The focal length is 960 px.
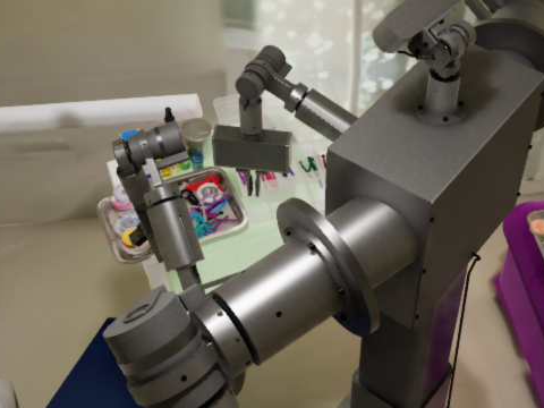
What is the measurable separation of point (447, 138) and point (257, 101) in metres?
0.68

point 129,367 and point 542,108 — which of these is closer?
point 129,367

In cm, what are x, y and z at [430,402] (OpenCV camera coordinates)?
(30.4, 38.3, 184.1)

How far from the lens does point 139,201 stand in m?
1.74

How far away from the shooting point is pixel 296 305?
49.38 inches

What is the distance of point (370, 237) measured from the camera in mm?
1290

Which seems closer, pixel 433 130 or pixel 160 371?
pixel 160 371

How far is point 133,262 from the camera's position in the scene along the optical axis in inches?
81.34

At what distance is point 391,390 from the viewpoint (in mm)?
1807

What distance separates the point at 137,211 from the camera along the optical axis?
1.77 m

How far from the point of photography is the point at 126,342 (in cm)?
120.0

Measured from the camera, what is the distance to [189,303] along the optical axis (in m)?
1.26

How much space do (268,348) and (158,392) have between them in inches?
6.06

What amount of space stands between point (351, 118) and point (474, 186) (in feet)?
1.91

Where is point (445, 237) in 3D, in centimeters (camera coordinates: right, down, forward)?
(24.9, 4.8, 137.1)

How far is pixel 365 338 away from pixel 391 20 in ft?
2.33

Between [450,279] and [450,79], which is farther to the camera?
[450,279]
